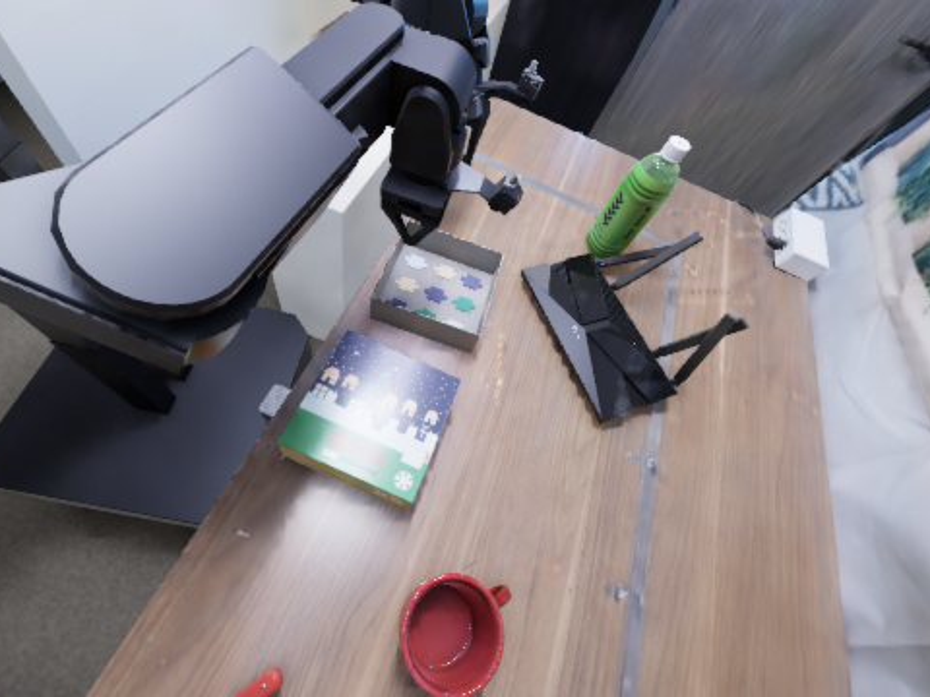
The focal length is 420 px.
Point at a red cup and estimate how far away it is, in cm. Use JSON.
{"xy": [452, 647], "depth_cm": 42.1}
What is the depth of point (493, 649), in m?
0.369
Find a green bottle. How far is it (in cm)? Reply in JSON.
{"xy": [628, 212], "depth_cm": 63.9}
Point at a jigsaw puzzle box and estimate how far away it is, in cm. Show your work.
Position in the image: (402, 405)
Edges: (341, 481), (399, 352)
Apparent size = sqrt((399 - 341)^2 + (481 - 352)^2) = 141 px
Physical size: about 16.1 cm
Depth = focal length * physical size / apparent size = 420 * 16.1 / 141 = 48.0 cm
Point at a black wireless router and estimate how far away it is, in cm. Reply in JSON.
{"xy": [582, 287], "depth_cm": 64.9}
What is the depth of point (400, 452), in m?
0.455
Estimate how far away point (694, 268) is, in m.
0.771
